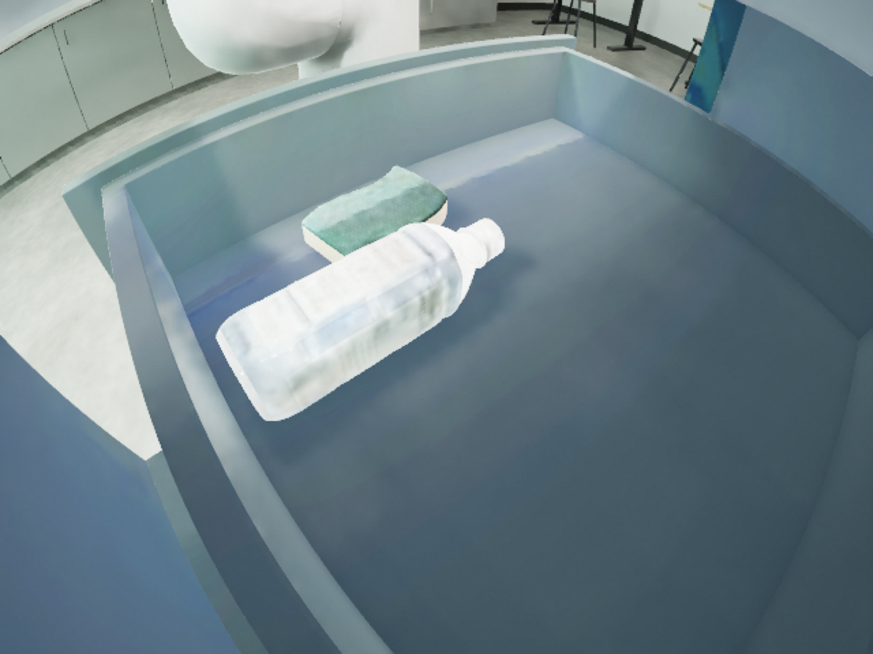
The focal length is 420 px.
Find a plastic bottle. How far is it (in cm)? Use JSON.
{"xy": [348, 316], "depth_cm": 22.5}
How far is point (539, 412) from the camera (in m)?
0.255
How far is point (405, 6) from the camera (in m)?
0.367
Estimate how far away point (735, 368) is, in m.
0.278
